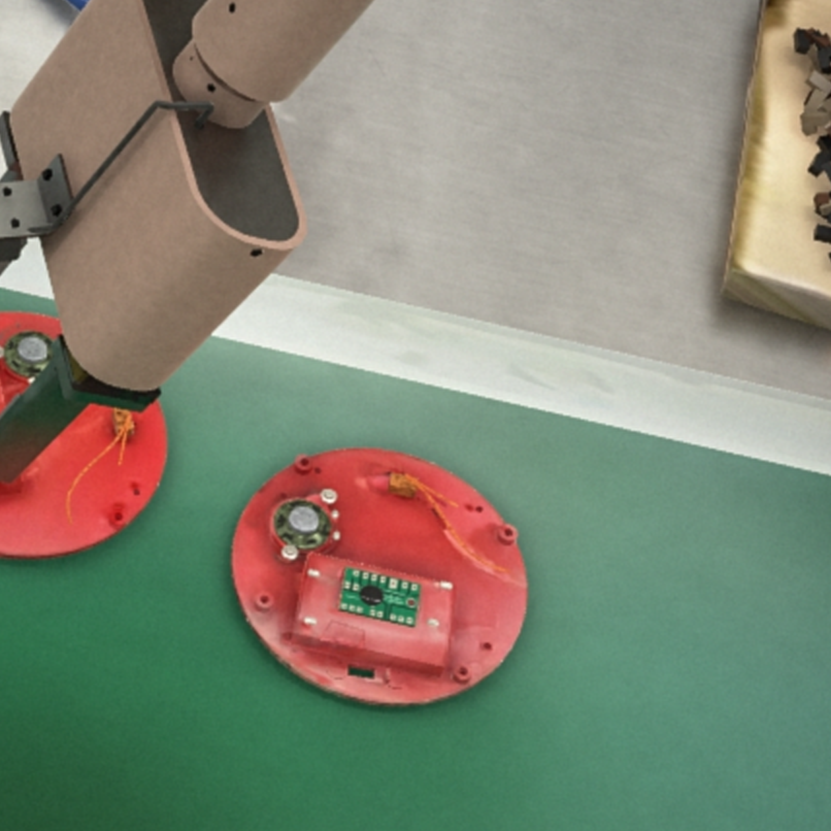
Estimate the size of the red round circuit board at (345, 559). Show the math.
Real size ≈ 12.7 cm
Endpoints: (244, 509), (514, 644)
Apparent size = √((514 − 244)² + (644 − 509)²) = 302 px
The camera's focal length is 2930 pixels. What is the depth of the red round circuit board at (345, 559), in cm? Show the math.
Distance = focal length × real size / apparent size = 2930 × 12.7 / 302 = 123.2 cm
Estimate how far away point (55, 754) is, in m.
1.175
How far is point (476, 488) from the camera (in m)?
1.283
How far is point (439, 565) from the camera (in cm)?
124.9
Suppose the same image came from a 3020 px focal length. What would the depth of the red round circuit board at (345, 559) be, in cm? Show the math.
Distance = focal length × real size / apparent size = 3020 × 12.7 / 302 = 127.0 cm
